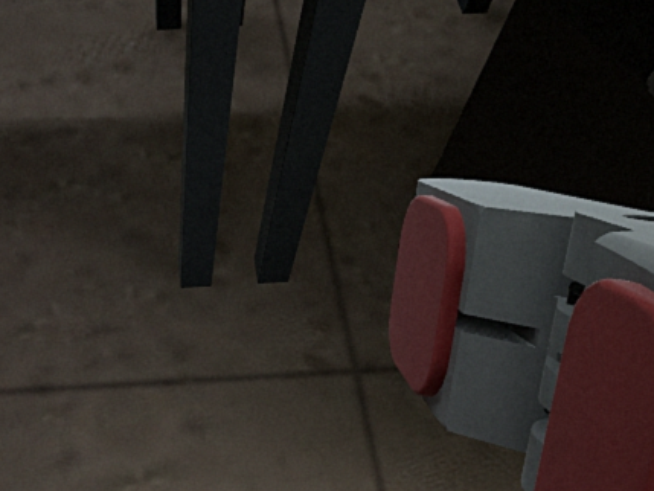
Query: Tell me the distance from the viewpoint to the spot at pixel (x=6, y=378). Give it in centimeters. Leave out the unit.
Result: 83.3
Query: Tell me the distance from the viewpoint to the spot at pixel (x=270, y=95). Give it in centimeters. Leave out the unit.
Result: 117.1
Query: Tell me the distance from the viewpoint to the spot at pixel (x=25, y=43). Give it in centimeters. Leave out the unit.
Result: 115.3
